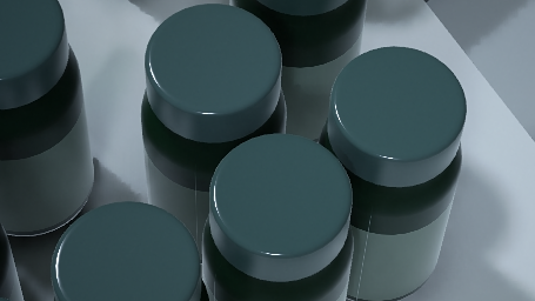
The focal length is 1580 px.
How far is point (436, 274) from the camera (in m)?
0.589
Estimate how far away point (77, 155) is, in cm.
55.7
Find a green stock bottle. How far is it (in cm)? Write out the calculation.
Location: (268, 292)
Opposite edges: (202, 262), (351, 262)
Apparent size = 351 - 202 = 149 px
Real size ≈ 4.8 cm
Depth = focal length × real size / apparent size = 1580 × 4.8 / 149 = 50.9 cm
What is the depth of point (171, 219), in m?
0.475
